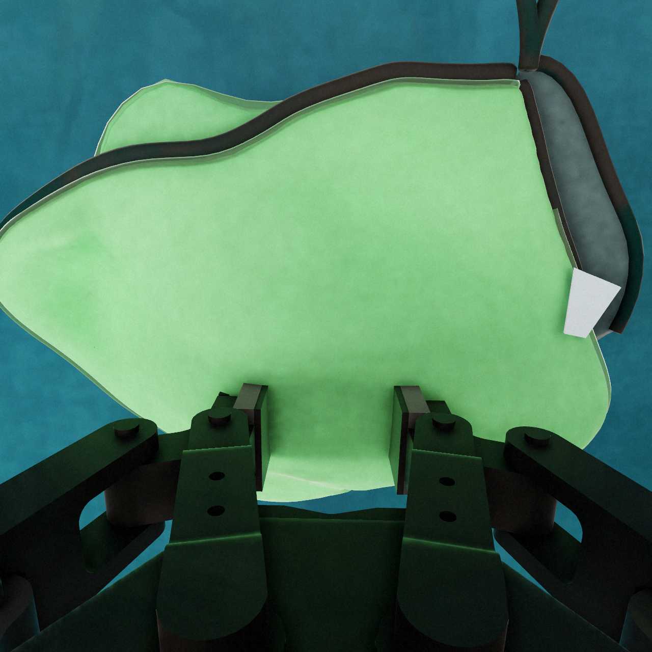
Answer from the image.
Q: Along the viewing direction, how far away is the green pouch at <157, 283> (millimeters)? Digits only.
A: 151
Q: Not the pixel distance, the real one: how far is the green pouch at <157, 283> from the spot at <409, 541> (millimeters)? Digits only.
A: 111
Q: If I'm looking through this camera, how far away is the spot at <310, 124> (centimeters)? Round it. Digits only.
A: 15
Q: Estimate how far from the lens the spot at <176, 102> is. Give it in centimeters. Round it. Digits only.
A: 16
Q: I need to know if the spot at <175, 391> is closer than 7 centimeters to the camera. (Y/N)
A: N
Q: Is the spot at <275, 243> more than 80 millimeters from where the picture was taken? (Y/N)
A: Y
